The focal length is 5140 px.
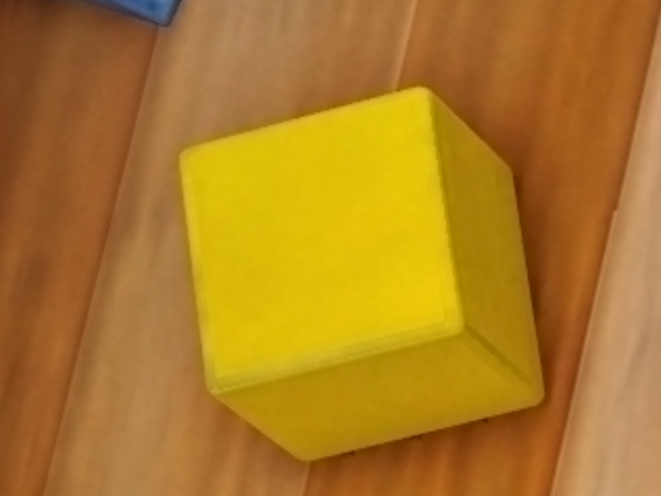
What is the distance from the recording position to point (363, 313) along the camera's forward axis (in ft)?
1.798

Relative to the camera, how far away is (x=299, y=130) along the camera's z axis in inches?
21.96

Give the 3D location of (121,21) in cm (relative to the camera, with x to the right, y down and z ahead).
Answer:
(-2.4, -2.7, 60.4)

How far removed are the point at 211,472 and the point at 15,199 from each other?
0.044 meters

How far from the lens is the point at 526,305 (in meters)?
0.569

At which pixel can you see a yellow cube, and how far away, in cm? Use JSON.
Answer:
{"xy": [361, 232], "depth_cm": 55.1}

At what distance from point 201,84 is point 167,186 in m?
0.013

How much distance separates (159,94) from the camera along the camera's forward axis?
0.599 meters

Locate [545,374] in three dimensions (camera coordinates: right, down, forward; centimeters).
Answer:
(2.4, 1.4, 57.0)

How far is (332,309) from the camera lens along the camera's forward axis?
549mm

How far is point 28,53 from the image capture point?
60.7 cm

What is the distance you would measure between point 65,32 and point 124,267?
31mm

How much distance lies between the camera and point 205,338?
554 millimetres

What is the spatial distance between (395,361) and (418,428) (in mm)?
22

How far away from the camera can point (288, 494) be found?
57.7 cm
